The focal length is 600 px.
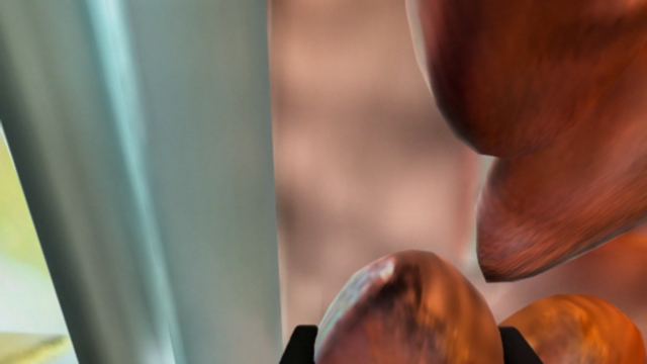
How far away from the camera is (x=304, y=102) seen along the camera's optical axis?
4.08 inches

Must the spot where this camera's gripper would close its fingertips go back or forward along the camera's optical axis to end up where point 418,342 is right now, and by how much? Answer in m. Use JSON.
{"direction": "back", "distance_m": 0.022}

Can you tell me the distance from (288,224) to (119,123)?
5.8 cm

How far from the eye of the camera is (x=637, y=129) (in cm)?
7.3

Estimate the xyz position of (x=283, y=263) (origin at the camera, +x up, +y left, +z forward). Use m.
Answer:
(-0.017, 0.008, 0.125)

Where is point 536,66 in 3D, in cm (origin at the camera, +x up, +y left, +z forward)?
(1.3, -2.4, 6.8)

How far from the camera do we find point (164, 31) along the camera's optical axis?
0.068m

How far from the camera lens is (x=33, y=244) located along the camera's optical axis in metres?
0.144

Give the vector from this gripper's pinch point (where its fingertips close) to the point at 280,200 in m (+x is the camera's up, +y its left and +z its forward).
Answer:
(0.026, 0.022, 0.004)

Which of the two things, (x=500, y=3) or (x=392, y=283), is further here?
(x=392, y=283)

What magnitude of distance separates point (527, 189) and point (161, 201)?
0.163ft

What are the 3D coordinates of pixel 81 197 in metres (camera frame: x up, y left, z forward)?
(-0.002, 0.028, 0.071)

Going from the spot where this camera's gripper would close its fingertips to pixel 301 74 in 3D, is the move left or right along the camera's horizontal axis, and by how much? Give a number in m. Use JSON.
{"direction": "left", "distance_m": 0.017}

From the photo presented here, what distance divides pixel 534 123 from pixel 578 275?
0.190 feet

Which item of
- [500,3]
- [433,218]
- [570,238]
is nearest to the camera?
[500,3]

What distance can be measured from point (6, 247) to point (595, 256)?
0.132 metres

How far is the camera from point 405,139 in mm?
105

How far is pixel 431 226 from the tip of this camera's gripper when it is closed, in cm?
2.2

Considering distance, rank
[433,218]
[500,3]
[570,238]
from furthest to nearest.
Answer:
[433,218] → [570,238] → [500,3]

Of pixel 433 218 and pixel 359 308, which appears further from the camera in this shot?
pixel 433 218

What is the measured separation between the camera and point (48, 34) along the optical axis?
2.36 inches

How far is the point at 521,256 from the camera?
0.091 meters

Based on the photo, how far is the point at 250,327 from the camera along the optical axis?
116 millimetres

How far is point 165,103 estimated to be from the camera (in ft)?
0.232

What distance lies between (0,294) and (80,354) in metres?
0.083

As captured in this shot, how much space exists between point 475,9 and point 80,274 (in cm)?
5.8
